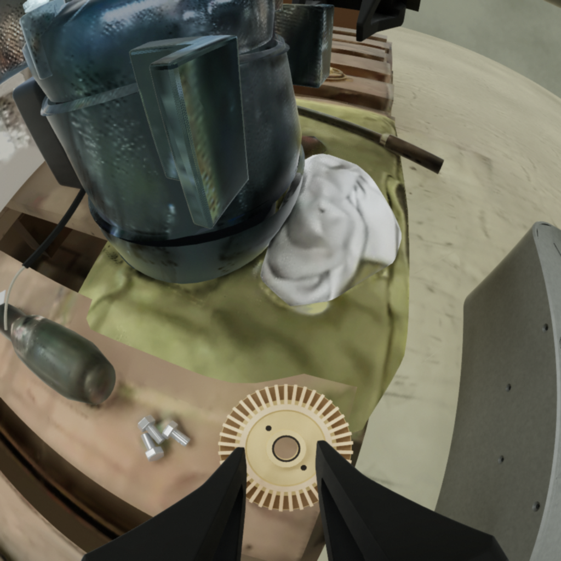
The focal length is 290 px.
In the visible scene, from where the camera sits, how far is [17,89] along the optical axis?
0.087m

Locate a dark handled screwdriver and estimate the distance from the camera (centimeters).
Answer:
(50, 357), 10.1 centimeters

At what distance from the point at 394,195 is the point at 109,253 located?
21.3 centimetres

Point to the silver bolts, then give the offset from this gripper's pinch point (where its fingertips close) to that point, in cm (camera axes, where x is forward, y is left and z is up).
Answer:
(156, 453), offset (0.9, 5.6, -1.1)

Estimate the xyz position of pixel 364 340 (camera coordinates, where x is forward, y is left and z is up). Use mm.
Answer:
(144, -44, -32)

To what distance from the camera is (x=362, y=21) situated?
10.5cm

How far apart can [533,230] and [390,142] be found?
0.220 metres

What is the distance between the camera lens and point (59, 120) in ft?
0.234

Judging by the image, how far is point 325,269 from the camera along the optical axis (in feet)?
0.458

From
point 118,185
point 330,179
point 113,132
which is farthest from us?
point 330,179

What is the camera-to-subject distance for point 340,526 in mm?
66

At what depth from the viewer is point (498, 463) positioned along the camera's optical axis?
0.190 m

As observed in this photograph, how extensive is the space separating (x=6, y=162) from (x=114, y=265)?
229 millimetres

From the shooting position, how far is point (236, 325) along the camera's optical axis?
146 millimetres

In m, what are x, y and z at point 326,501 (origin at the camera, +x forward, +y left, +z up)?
(0.075, -0.015, -0.073)

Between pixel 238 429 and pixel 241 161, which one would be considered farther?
pixel 238 429

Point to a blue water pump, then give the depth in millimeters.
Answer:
[211,169], 68 millimeters

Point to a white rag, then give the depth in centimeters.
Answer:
(362,241), 14.2 centimeters

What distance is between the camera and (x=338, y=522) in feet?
0.222

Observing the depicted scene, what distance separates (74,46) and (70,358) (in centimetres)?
12.3

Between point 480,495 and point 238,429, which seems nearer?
point 238,429
